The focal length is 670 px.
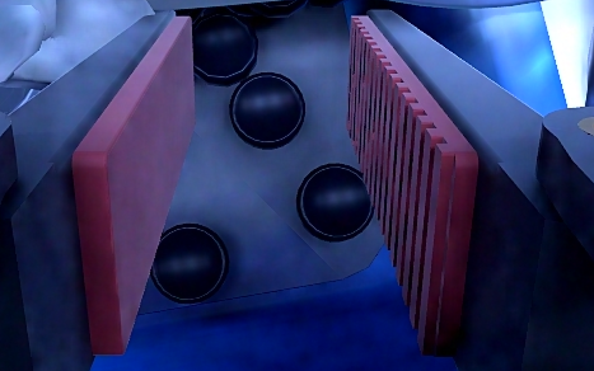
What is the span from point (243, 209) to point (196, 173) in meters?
0.013

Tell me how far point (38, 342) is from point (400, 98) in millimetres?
47

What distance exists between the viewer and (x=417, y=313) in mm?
70

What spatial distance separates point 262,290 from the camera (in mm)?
144

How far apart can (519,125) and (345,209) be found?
8.0 centimetres

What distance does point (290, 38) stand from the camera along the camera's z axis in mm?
151

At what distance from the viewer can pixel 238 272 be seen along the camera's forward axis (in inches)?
5.67

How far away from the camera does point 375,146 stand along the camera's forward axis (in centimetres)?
9.4

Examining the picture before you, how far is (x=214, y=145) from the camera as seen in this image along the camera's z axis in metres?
0.147

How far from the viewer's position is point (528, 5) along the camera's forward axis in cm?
11.8

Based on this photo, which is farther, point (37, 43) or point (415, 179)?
point (37, 43)

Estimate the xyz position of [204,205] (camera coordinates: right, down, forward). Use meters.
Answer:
(-0.020, 0.004, 0.145)

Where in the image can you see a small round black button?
[269,120]

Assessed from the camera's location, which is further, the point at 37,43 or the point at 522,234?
the point at 37,43

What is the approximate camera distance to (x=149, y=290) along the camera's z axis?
14.2 cm

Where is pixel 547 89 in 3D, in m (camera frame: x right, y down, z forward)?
(0.043, -0.016, 0.116)

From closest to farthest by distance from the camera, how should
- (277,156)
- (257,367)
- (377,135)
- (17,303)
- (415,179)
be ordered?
(17,303) < (415,179) < (377,135) < (257,367) < (277,156)

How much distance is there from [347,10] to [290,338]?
7.4 centimetres
